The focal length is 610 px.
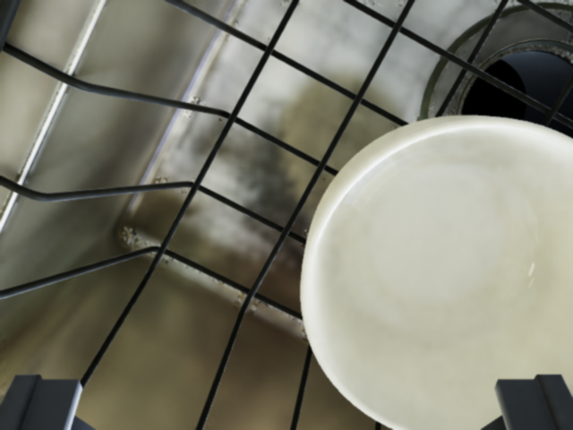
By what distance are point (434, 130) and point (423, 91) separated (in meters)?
0.16

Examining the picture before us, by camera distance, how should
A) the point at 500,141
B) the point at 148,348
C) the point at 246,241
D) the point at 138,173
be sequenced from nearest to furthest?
1. the point at 500,141
2. the point at 148,348
3. the point at 138,173
4. the point at 246,241

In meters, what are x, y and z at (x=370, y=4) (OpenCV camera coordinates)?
(0.041, -0.104, 0.299)

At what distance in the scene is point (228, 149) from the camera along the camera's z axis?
31.7 cm

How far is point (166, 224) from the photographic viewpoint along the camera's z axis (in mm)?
327

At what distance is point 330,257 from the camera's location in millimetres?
215

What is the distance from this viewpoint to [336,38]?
303 mm

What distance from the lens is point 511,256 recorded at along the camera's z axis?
8.70 inches

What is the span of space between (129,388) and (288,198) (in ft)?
0.45

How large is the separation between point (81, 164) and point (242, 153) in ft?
0.43

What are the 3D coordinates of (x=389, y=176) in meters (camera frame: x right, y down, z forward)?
(0.036, -0.013, 0.214)

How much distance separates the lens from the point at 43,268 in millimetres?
217

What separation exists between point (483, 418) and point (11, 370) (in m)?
0.15

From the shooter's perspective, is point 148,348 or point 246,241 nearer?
point 148,348

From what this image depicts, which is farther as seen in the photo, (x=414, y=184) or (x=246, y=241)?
(x=246, y=241)

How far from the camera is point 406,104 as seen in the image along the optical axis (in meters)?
0.31

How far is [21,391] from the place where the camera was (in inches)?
4.36

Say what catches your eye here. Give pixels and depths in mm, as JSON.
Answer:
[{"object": "black wire sink rack", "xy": [9, 16], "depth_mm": 134}]
